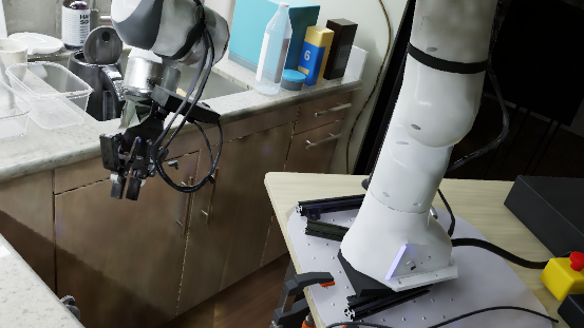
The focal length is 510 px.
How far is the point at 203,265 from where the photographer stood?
1648 mm

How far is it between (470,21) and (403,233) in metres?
0.356

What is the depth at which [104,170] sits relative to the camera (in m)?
1.136

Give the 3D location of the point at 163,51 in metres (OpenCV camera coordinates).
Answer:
(-0.188, -0.165, 0.741)

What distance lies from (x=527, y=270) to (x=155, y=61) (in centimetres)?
86.8

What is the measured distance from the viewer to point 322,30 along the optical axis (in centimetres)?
158.7

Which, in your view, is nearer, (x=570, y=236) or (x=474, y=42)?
(x=474, y=42)

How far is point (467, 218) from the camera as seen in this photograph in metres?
1.227

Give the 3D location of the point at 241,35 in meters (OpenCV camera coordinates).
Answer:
(-0.164, -0.414, 1.641)

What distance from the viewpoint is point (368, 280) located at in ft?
2.905

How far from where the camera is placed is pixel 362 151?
76.33 inches

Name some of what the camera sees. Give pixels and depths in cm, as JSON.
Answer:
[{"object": "drawer", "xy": [311, 142], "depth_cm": 176.9}]

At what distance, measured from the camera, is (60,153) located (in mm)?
1005

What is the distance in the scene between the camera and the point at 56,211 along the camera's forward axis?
3.564 ft

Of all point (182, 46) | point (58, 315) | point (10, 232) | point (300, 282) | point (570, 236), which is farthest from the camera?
point (570, 236)

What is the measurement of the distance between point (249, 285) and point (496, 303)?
48.15 inches

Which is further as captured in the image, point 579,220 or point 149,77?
point 579,220

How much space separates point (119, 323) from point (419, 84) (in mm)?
1158
